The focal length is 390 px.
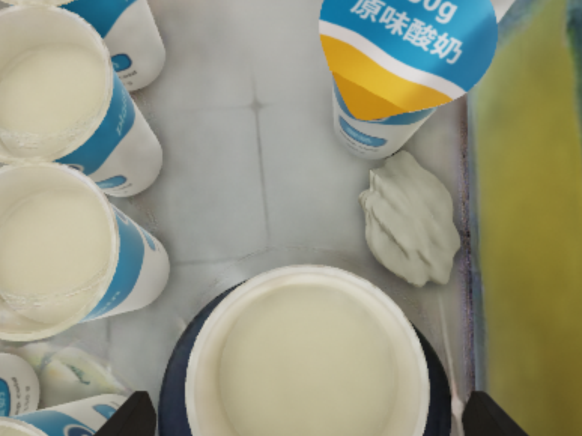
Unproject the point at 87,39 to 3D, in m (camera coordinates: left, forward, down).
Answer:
(0.091, 0.186, -0.080)

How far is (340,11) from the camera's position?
172mm

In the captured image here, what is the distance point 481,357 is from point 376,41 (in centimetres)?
16.5

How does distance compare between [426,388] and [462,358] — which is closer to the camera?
[426,388]

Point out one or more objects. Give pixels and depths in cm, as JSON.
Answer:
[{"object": "sealed cup", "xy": [436, 41], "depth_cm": 16.8}]

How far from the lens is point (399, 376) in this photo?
0.13 m

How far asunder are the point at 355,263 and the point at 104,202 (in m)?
0.14

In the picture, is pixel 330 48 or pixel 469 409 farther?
pixel 330 48

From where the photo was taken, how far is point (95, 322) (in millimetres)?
236

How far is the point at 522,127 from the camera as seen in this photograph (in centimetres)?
17.7

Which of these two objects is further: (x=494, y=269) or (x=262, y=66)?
(x=262, y=66)

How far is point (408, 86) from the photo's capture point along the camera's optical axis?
164 millimetres

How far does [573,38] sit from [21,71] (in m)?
0.24

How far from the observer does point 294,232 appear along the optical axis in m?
0.24

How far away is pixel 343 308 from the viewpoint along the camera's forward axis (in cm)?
13.5

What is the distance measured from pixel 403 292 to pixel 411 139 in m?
0.10

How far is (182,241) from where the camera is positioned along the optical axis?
0.804 feet

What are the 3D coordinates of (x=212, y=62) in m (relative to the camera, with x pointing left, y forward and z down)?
(0.052, 0.271, -0.103)
